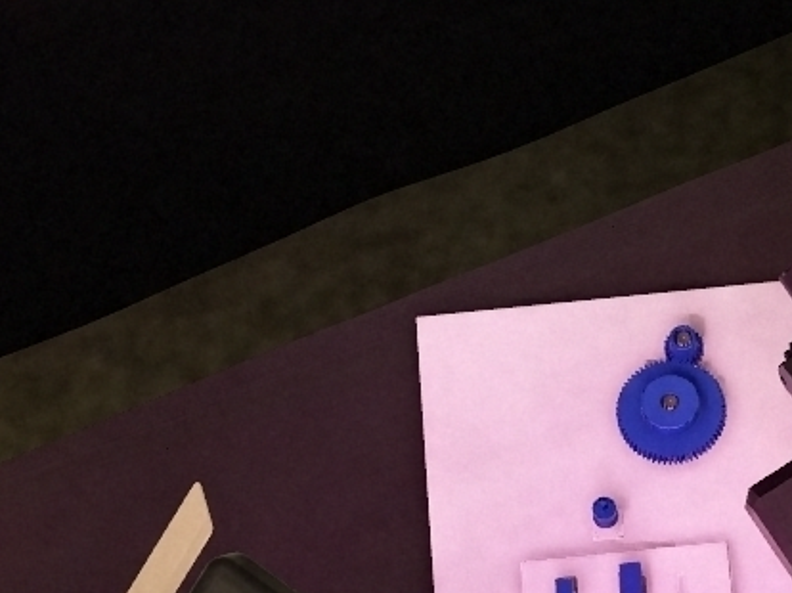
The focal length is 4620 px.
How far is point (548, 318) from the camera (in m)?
2.67
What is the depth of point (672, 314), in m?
2.66
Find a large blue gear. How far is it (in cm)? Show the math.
Pixel: (685, 437)
Edge pixels: (616, 411), (726, 411)
Size in pixels = 726 - 616 = 110 px
Physical size: about 6.3 cm
Depth = focal length * physical size / size in pixels = 4620 * 6.3 / 110 = 264.6 cm
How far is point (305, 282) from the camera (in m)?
3.63
